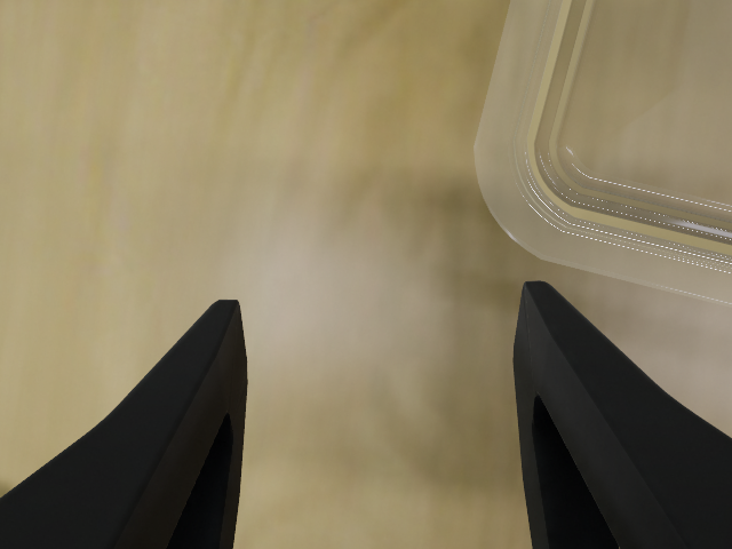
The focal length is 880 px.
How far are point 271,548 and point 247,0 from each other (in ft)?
0.484

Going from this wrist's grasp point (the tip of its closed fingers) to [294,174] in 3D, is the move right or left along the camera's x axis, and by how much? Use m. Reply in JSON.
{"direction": "left", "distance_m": 0.021}

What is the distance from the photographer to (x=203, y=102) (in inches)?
9.19

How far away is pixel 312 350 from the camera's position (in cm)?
23.4

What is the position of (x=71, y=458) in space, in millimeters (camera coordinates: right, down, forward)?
(-25, 16, 76)

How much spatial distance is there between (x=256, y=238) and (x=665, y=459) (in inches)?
6.87

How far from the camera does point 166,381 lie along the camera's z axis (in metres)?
0.090

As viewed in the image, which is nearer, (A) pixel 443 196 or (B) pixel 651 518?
(B) pixel 651 518

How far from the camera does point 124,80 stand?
0.779 feet

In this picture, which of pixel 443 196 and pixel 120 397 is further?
pixel 120 397

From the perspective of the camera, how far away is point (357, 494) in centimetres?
23.6

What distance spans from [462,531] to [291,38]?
0.136m

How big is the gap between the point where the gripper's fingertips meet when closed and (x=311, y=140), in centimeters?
12.0

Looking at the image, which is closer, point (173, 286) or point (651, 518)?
point (651, 518)

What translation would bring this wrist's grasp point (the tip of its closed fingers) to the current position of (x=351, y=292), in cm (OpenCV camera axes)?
(-0.6, -0.2, 11.3)

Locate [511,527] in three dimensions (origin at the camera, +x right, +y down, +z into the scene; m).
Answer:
(0.038, 0.066, 0.228)

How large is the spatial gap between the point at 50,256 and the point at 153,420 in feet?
0.591

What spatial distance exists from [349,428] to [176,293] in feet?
0.196

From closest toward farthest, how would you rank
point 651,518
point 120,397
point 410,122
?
point 651,518
point 410,122
point 120,397

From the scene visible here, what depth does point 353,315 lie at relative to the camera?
231 mm

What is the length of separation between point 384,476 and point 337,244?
0.063 meters

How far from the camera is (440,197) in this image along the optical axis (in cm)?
22.3

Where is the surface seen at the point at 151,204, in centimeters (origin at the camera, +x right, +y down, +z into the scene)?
(-5.8, -1.9, 23.9)

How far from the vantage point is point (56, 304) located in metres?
0.248

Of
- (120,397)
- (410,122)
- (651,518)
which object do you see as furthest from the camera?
(120,397)

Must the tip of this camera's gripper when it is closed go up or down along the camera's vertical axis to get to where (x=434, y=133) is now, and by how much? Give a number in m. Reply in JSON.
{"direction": "up", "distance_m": 0.042}

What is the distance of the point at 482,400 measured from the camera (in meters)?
0.226
